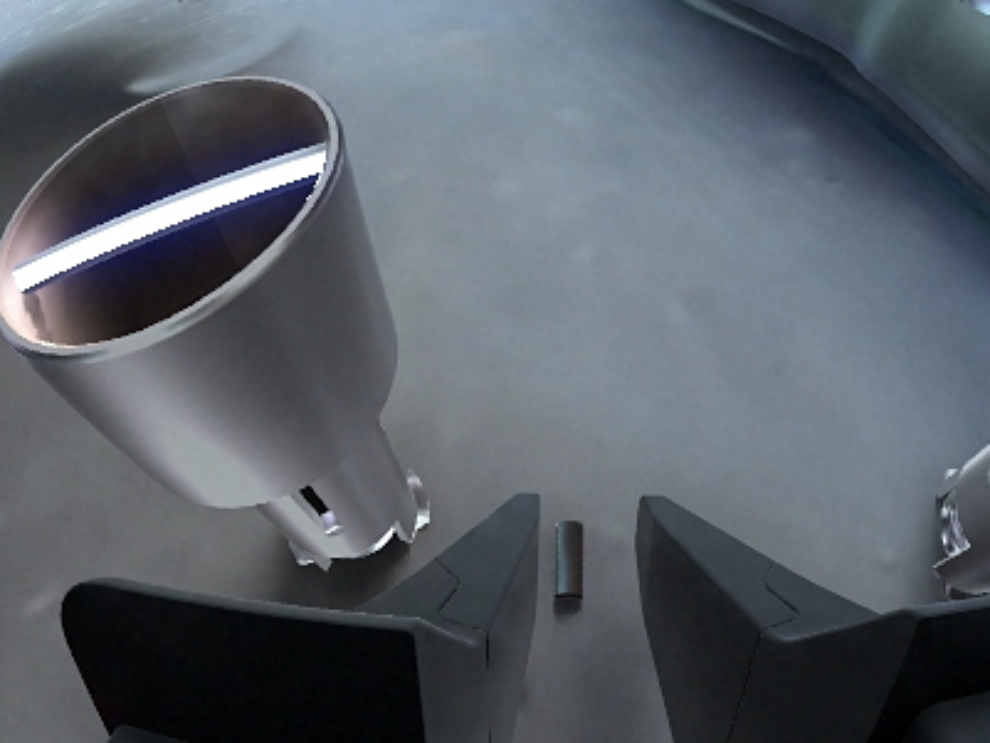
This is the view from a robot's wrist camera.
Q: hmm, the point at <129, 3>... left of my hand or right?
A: left
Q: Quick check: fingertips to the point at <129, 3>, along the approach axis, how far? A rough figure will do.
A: 25 centimetres
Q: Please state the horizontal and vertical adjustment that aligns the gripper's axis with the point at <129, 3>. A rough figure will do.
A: left by 27 centimetres, then up by 20 centimetres
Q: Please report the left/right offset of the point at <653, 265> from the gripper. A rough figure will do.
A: right by 2 centimetres
